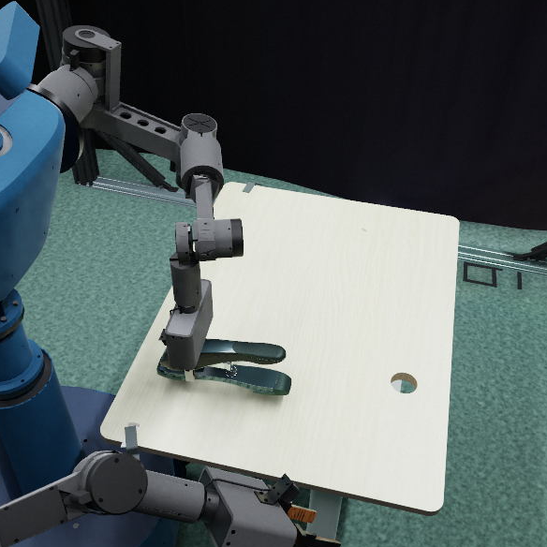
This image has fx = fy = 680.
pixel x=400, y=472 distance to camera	1.1 m
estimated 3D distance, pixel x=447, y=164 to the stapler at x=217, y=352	1.7 m
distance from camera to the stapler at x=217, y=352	1.2 m
